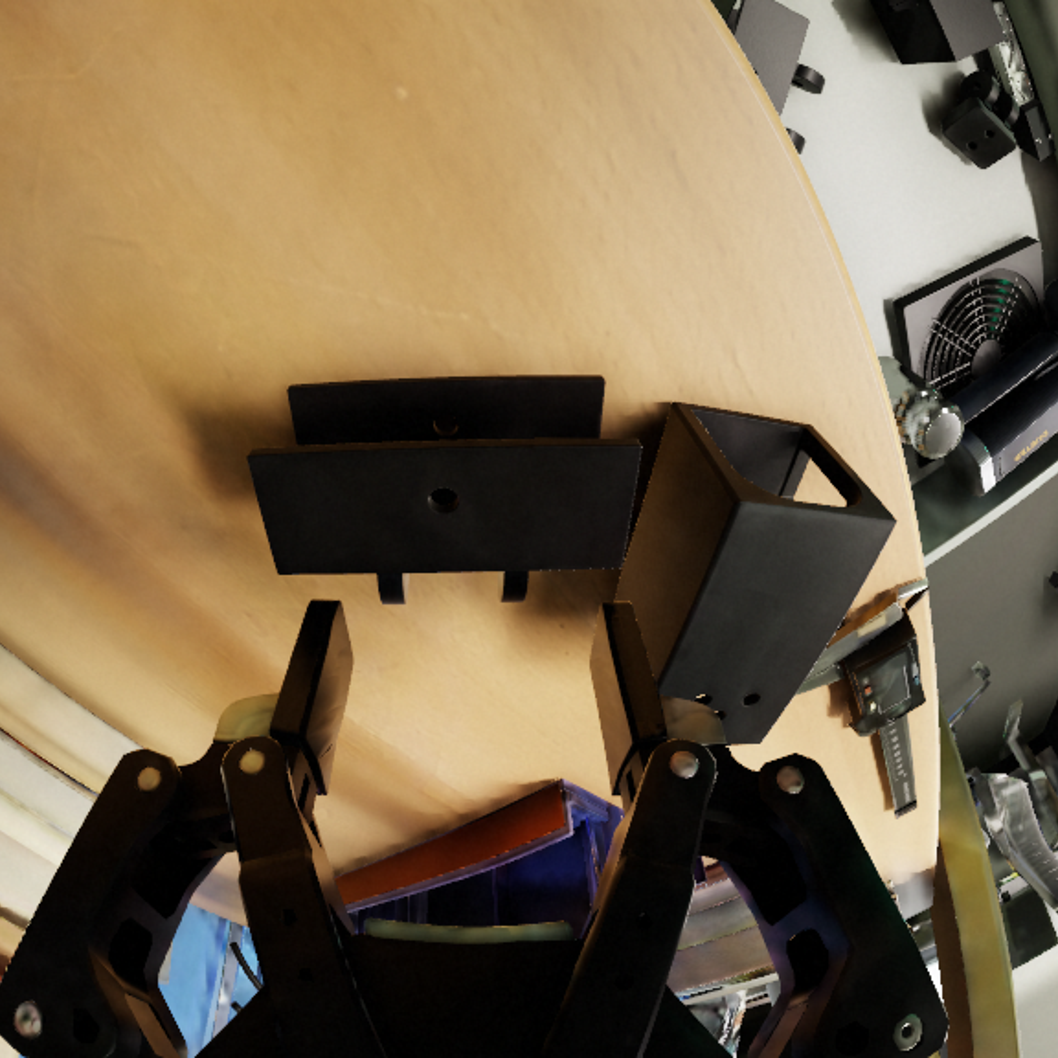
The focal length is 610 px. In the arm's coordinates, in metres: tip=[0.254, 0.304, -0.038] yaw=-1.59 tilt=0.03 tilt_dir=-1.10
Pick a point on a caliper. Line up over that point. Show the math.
Caliper: pixel (893, 640)
Spot straight below the gripper: (469, 527)
Offset right in the image ≈ 0.157 m
Offset up in the image ≈ -0.046 m
Image right, in the arm's axes = (cos(yaw), sin(yaw)) = (cos(-1.59), sin(-1.59)) = (-0.019, -1.000)
Image up, in the arm's axes = (-sin(yaw), cos(yaw)) = (1.000, -0.019)
Move = offset right · image right + offset up · image up = 0.157 · (-0.019, -1.000) + (-0.046) · (1.000, -0.019) = (-0.049, -0.156) m
Goal = tip + move = (0.254, 0.304) + (-0.049, -0.156) = (0.205, 0.148) m
Distance to move = √((-0.049)² + (-0.156)²) = 0.164 m
Already lined up (within 0.02 m)? 0.164 ≥ 0.02, so no
